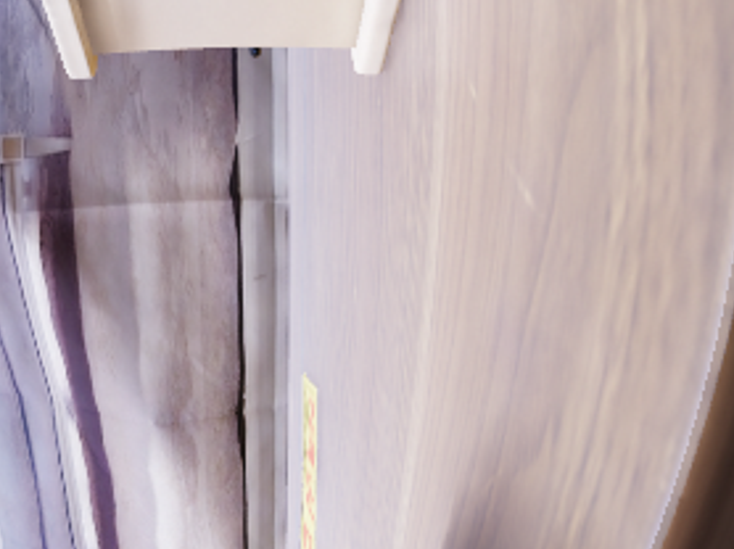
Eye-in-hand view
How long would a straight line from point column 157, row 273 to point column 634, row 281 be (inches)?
23.7 inches.
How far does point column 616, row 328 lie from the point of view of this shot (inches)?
3.4 inches.
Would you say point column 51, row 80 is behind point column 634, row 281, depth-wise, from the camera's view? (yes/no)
Yes.
